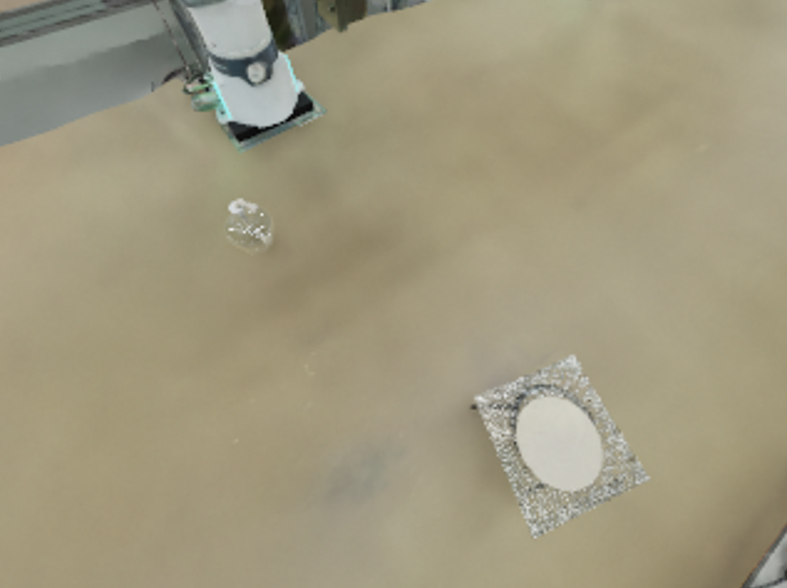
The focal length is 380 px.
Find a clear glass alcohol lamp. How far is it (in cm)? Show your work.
Pixel: (251, 239)
Endpoints: (223, 230), (272, 230)
Apparent size = 272 - 223 = 49 px
Physical size ≈ 7.4 cm
Depth = focal length * physical size / apparent size = 380 * 7.4 / 49 = 57.4 cm
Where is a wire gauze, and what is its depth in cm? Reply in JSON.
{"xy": [562, 435], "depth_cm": 37.6}
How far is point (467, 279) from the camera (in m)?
0.610
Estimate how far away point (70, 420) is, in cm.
50.1
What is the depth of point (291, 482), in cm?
46.7
